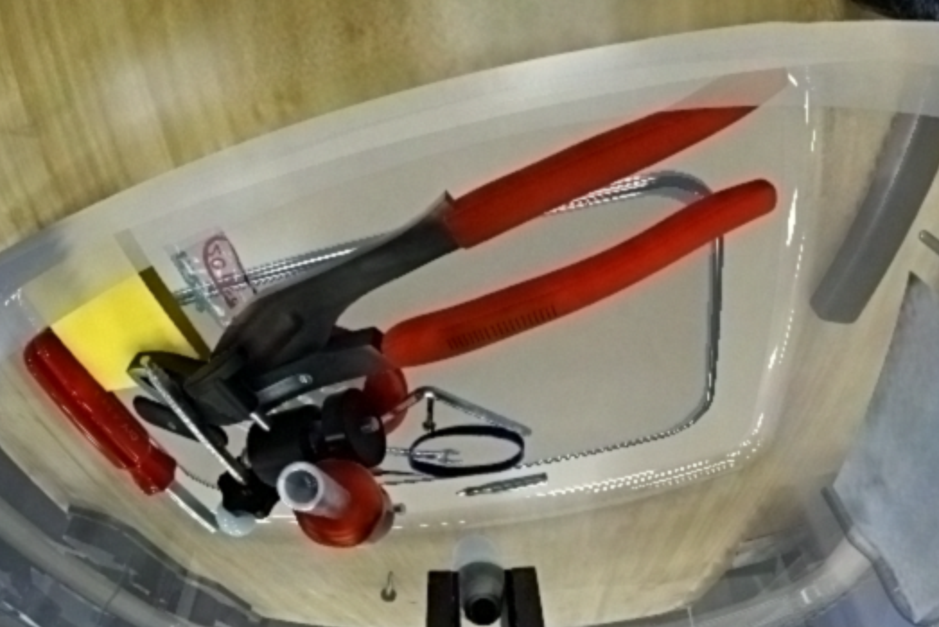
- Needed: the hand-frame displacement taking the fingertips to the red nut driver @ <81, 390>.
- left: 17.8 cm / up: 0.4 cm / forward: 7.6 cm
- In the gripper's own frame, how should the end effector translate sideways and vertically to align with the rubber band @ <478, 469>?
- right: 0.3 cm / down: 3.5 cm
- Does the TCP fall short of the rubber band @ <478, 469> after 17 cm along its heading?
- no
